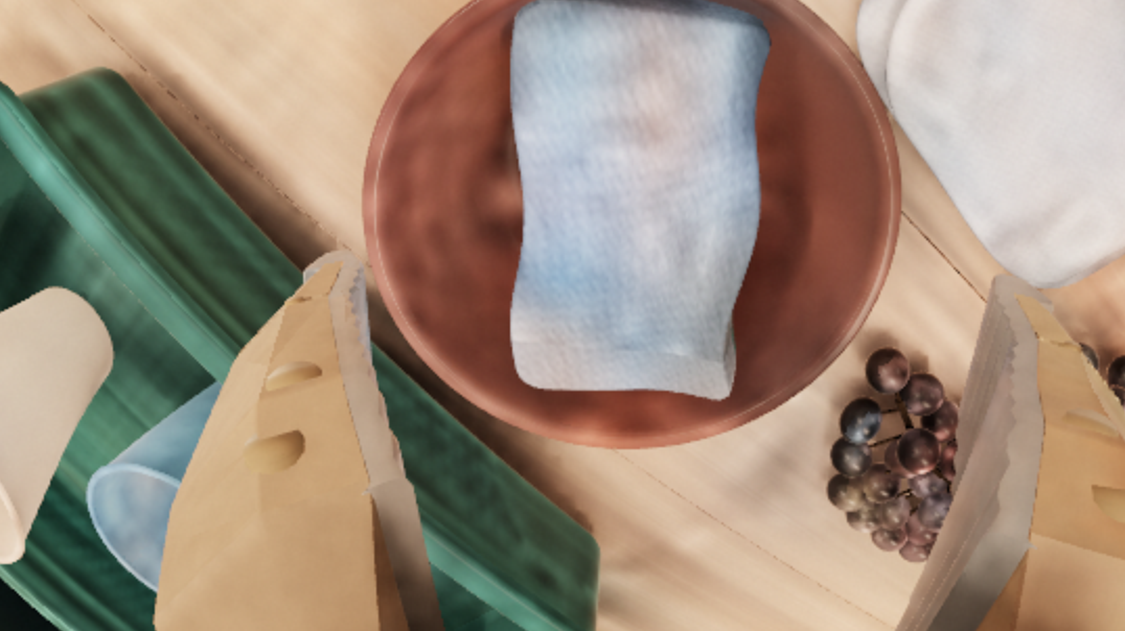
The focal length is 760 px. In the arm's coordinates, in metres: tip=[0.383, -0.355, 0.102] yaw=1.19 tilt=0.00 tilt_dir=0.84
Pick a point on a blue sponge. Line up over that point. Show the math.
Blue sponge: at (607, 239)
Going straight down, the gripper lands at: (673, 195)
Error right in the image ≈ -0.017 m
Error up in the image ≈ -0.013 m
Image right, in the arm's axes = (cos(yaw), sin(yaw)) = (cos(1.19), sin(1.19)) = (0.372, 0.928)
Image up, in the arm's axes = (-sin(yaw), cos(yaw)) = (-0.928, 0.372)
Move = error right · image right + error up · image up = -0.017 · (0.372, 0.928) + (-0.013) · (-0.928, 0.372) = (0.006, -0.021) m
Goal = tip + move = (0.383, -0.355) + (0.006, -0.021) = (0.389, -0.376) m
Distance to move = √(0.006² + (-0.021)²) = 0.022 m
Lined up to begin with (within 0.02 m)? 0.022 ≥ 0.02, so no
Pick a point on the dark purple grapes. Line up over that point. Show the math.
Dark purple grapes: at (875, 492)
Going straight down, the gripper lands at: (673, 195)
Error right in the image ≈ 0.089 m
Error up in the image ≈ -0.149 m
Image right, in the arm's axes = (cos(yaw), sin(yaw)) = (cos(1.19), sin(1.19)) = (0.372, 0.928)
Image up, in the arm's axes = (-sin(yaw), cos(yaw)) = (-0.928, 0.372)
Move = error right · image right + error up · image up = 0.089 · (0.372, 0.928) + (-0.149) · (-0.928, 0.372) = (0.171, 0.027) m
Goal = tip + move = (0.383, -0.355) + (0.171, 0.027) = (0.554, -0.328) m
Distance to move = √(0.171² + 0.027²) = 0.173 m
Lined up to begin with (within 0.02 m)? 0.173 ≥ 0.02, so no
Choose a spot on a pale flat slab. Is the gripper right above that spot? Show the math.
Pale flat slab: at (1080, 34)
Going straight down, the gripper lands at: (673, 195)
Error right in the image ≈ 0.144 m
Error up in the image ≈ 0.043 m
Image right, in the arm's axes = (cos(yaw), sin(yaw)) = (cos(1.19), sin(1.19)) = (0.372, 0.928)
Image up, in the arm's axes = (-sin(yaw), cos(yaw)) = (-0.928, 0.372)
Move = error right · image right + error up · image up = 0.144 · (0.372, 0.928) + 0.043 · (-0.928, 0.372) = (0.014, 0.150) m
Goal = tip + move = (0.383, -0.355) + (0.014, 0.150) = (0.397, -0.205) m
Distance to move = √(0.014² + 0.150²) = 0.151 m
Lined up (within 0.02 m)? 0.151 ≥ 0.02, so no
